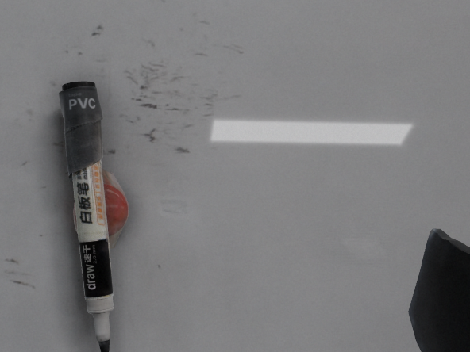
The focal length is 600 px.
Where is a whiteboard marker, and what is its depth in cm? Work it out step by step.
Location: (94, 208)
Edge pixels: (85, 81), (112, 309)
Span in pixels = sqrt((112 - 85)^2 + (309 - 81)^2) = 230 px
True span ≈ 11.6 cm
Distance = focal length * true span / span in pixels = 600 * 11.6 / 230 = 30.3 cm
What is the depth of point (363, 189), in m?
0.327
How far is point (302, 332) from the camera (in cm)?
32.4
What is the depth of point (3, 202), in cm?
32.6
